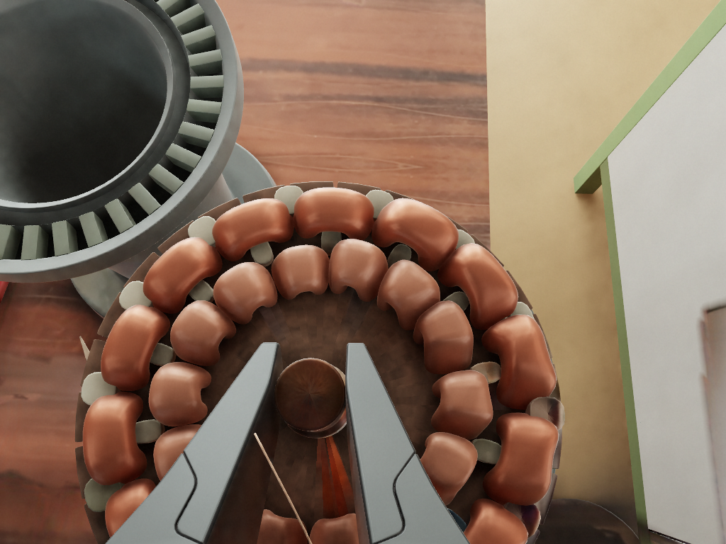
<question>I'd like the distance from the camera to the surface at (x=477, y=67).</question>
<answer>43.1 cm.</answer>
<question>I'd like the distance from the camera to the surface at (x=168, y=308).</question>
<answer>15.2 cm.</answer>
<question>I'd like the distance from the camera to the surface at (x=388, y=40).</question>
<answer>43.7 cm.</answer>
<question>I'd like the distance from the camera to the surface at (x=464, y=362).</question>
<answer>14.9 cm.</answer>
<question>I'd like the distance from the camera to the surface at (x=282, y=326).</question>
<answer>15.4 cm.</answer>
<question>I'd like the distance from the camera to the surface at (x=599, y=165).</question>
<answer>109.1 cm.</answer>
